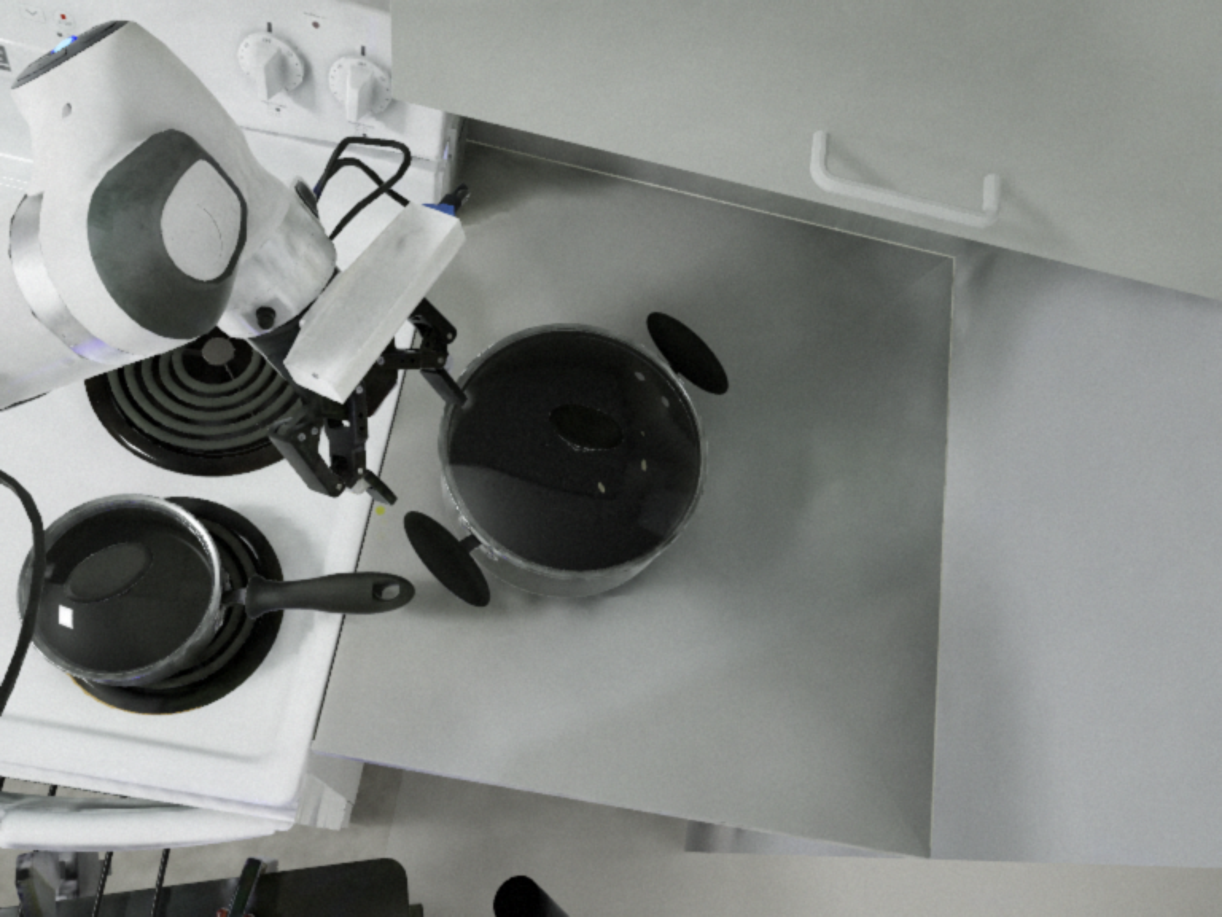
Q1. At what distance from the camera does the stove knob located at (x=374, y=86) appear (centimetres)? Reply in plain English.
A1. That's 86.3 cm.

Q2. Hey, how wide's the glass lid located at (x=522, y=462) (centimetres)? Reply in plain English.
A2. I'd put it at 23.1 cm.

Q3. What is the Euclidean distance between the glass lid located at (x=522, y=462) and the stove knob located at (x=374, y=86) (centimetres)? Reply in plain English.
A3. roughly 32.9 cm

